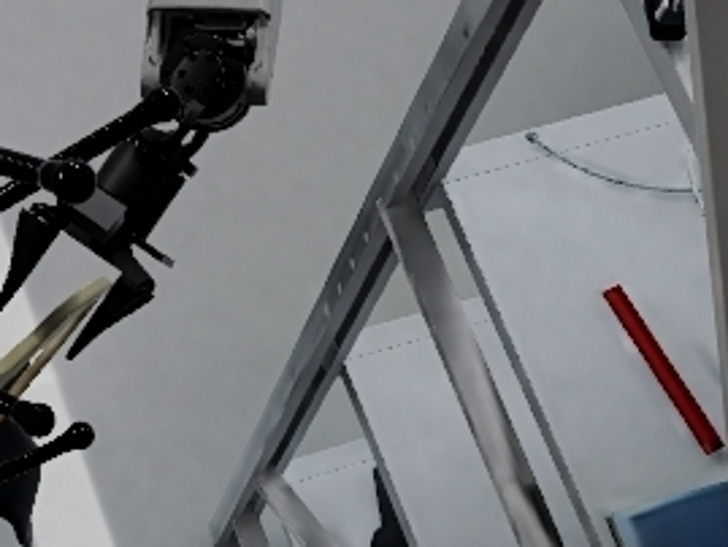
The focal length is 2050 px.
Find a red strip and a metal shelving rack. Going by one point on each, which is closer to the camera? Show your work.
Red strip: at (677, 399), depth ≈ 171.0 cm
Metal shelving rack: at (474, 494), depth ≈ 210.9 cm
Compare the depths: 171.0 < 210.9
Answer: red strip
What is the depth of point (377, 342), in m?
2.174
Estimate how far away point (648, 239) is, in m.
1.783
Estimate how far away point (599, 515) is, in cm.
166.5
